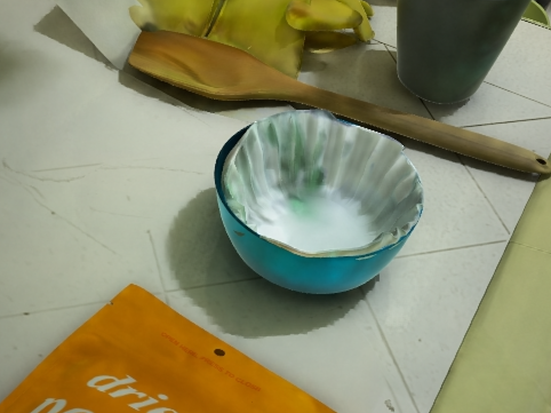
Prompt: closest to cam between the wooden utensil at column 244, row 77 and the blue bowl at column 332, row 275?
Response: The blue bowl, by the look of it.

Prompt: Give me the depth of the yellow rubber gloves at column 289, row 13. I need it in centimetres.
Response: It's roughly 60.6 centimetres from the lens.

Prompt: What's the distance from my viewpoint to the white paper filters at column 332, row 192? I need it in centimetres.
Response: I'd estimate 51.7 centimetres.

Prompt: Distance of the surface at column 87, row 382 from the lens? I need it in centimetres.
Response: Around 39.3 centimetres.

Prompt: If you stretched a string from the yellow rubber gloves at column 289, row 13 straight to the white paper filters at column 332, row 192, how long would it be? I need it in centimetres.
Response: Just about 16.1 centimetres.

Prompt: Which lies at a shorter distance from the camera: the surface at column 92, row 237 or the surface at column 469, row 151?
Response: That's the surface at column 92, row 237.

Prompt: Determine whether the grey cup at column 455, row 33 is positioned at a distance of less than 30 centimetres from the camera. (Y/N)
Response: N

